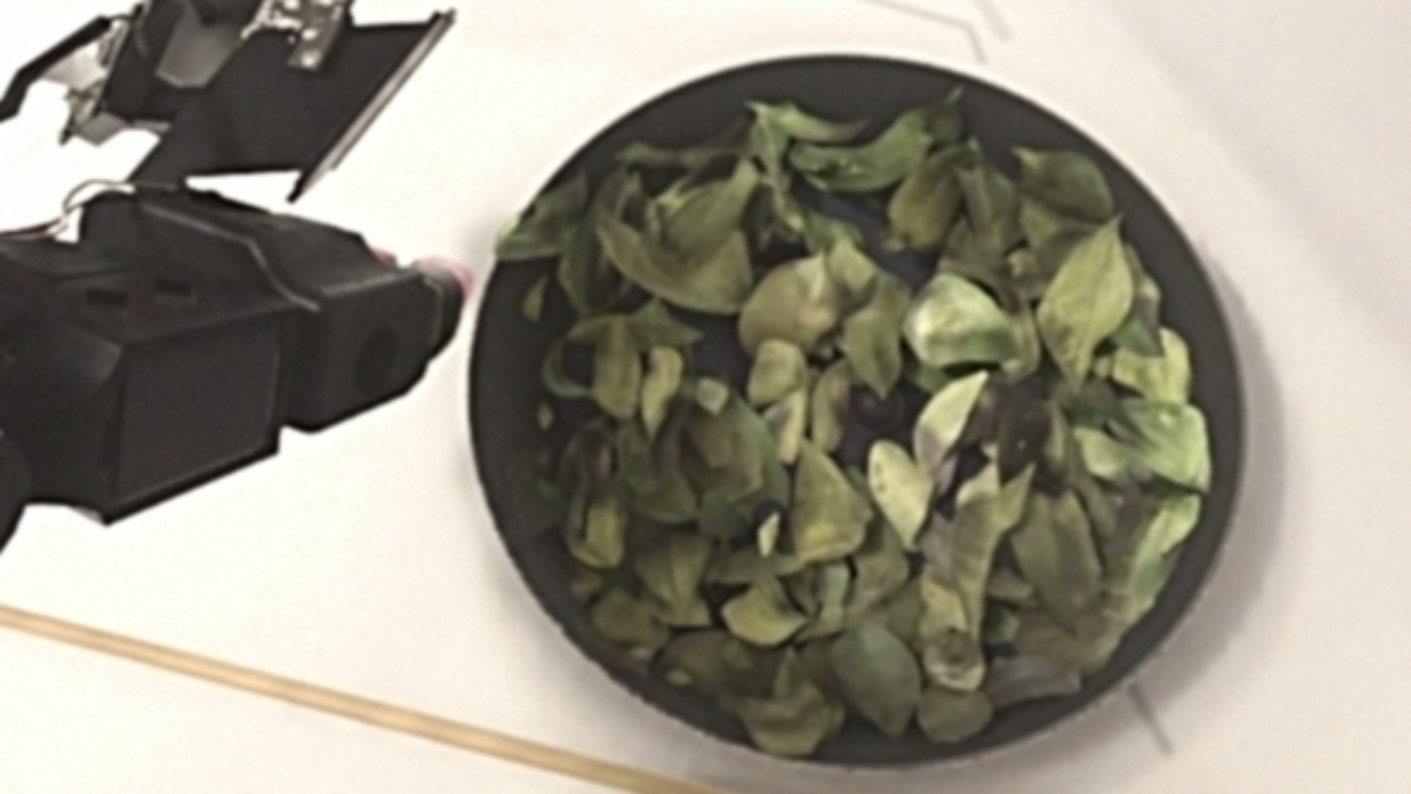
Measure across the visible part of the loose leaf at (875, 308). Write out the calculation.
Real size ~ 3.7 cm
Edges: (865, 381), (881, 267)
Size in pixels = sqrt((881 - 865)**2 + (381 - 267)**2) = 115 px
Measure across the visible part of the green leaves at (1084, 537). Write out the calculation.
Real size ~ 6.5 cm
Edges: (1081, 426), (1087, 647)
Size in pixels = sqrt((1087 - 1081)**2 + (647 - 426)**2) = 221 px
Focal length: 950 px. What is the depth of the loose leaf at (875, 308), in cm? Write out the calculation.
Depth = focal length * real size / size in pixels = 950 * 3.7 / 115 = 30.6 cm
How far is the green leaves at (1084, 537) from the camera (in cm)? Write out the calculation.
Depth = focal length * real size / size in pixels = 950 * 6.5 / 221 = 27.9 cm
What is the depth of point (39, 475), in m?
0.14
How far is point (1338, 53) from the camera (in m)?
0.26
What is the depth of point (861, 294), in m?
0.30
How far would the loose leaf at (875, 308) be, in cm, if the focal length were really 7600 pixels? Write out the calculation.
Depth = focal length * real size / size in pixels = 7600 * 3.7 / 115 = 244.5 cm
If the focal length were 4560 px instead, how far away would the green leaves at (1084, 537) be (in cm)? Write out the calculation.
Depth = focal length * real size / size in pixels = 4560 * 6.5 / 221 = 134.1 cm
